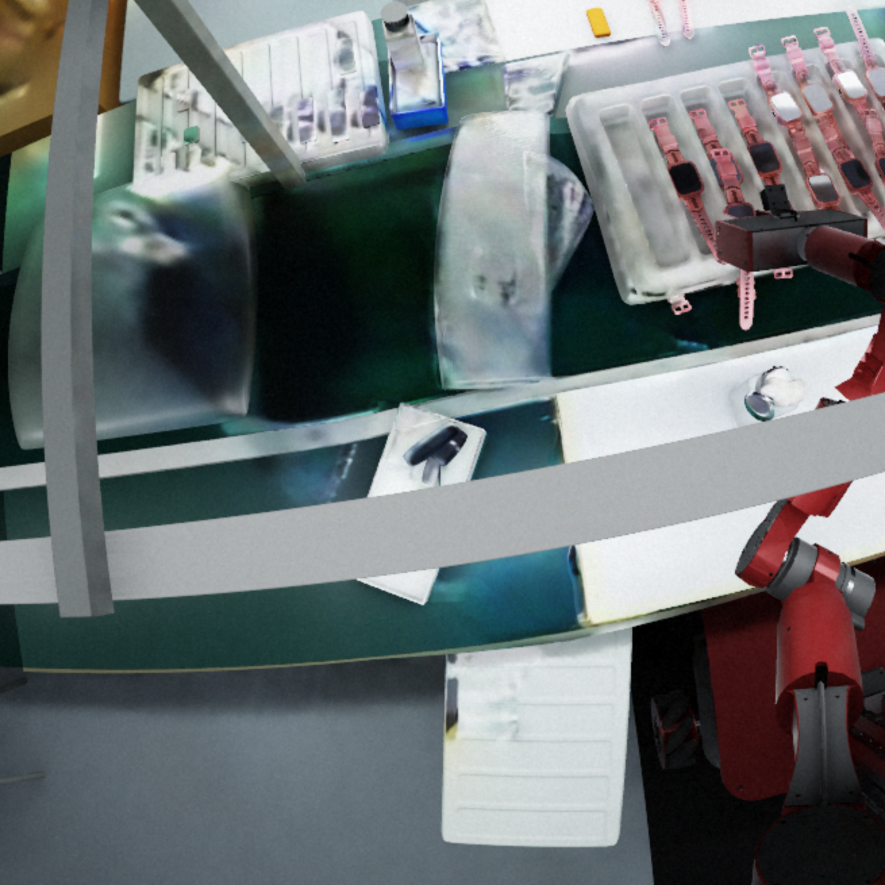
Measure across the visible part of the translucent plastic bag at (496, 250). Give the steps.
True size ~ 18.8 cm
Edge pixels: (435, 245), (572, 257)
Size in pixels = sqrt((572 - 435)**2 + (257 - 245)**2) = 138 px
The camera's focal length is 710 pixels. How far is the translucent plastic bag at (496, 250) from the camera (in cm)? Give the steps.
Distance from the camera = focal length * true size / size in pixels = 710 * 18.8 / 138 = 96.7 cm
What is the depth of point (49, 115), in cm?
130.7
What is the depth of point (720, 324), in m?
0.879
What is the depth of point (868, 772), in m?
0.892
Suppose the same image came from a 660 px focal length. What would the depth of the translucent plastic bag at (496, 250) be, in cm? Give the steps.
Distance from the camera = focal length * true size / size in pixels = 660 * 18.8 / 138 = 89.9 cm
